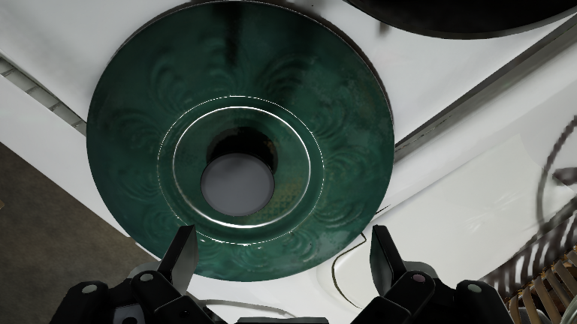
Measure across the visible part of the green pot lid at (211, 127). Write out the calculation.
Physical span ≈ 23.5 cm
Endpoints: (99, 78), (381, 203)
Span in the image = √((381 − 99)² + (203 − 78)²) = 308 px
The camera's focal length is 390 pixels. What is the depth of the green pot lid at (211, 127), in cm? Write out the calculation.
Depth = focal length × physical span / span in the image = 390 × 23.5 / 308 = 29.8 cm
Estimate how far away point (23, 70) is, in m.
0.306
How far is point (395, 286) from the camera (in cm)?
13.8
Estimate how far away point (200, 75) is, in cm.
26.0
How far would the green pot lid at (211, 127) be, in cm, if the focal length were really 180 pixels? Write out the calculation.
Depth = focal length × physical span / span in the image = 180 × 23.5 / 308 = 13.7 cm
